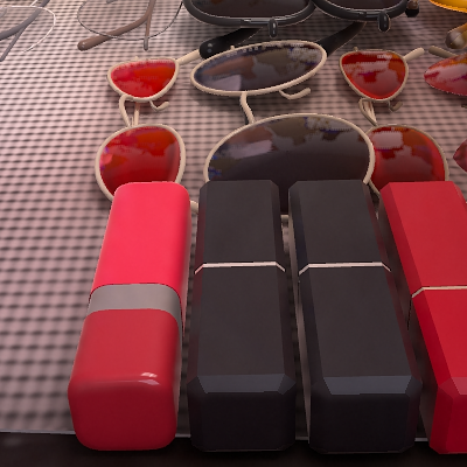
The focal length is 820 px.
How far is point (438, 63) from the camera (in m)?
0.32
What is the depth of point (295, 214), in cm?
20.2
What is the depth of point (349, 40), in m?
0.35
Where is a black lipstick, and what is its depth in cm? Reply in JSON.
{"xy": [381, 416], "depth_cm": 15.4}
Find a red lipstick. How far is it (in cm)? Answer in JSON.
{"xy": [118, 335], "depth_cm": 16.4}
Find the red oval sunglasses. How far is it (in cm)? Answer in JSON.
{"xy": [404, 148], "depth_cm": 25.2}
